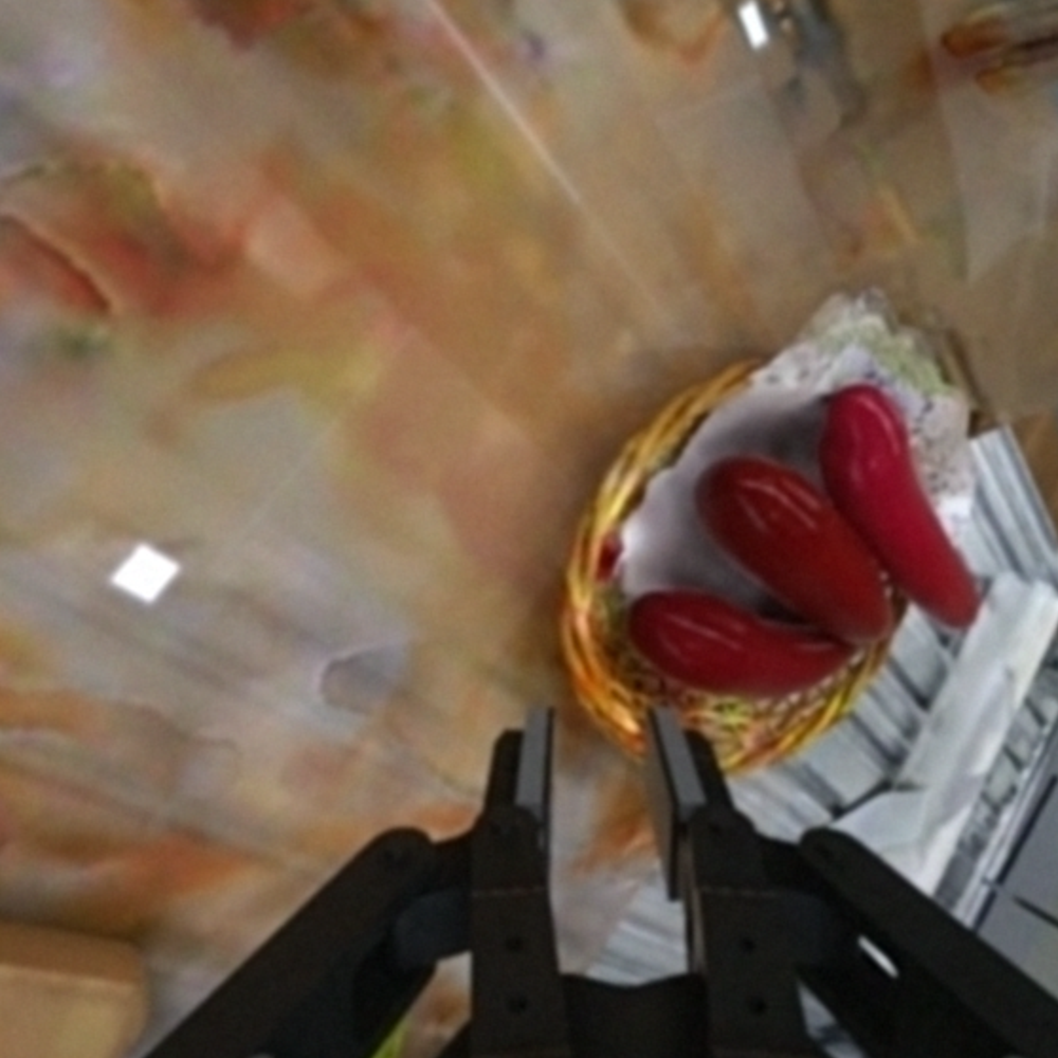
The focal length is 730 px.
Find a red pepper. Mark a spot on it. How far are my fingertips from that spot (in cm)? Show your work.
Where the fingertips would meet: pixel (601, 763), depth ≈ 17.1 cm
Red pepper: pixel (787, 564), depth ≈ 27.2 cm
Forward = object depth − fingertip depth = 27.2 − 17.1 = 10.1 cm
Right of the fingertips ≈ 7.5 cm
Down from the fingertips ≈ -3.0 cm
Distance = √(forward² + right² + down²) = √(10.1² + 7.5² + (-3.0)²) = 12.9 cm
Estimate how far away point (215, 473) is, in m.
0.203
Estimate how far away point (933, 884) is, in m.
0.421
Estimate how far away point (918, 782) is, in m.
0.437
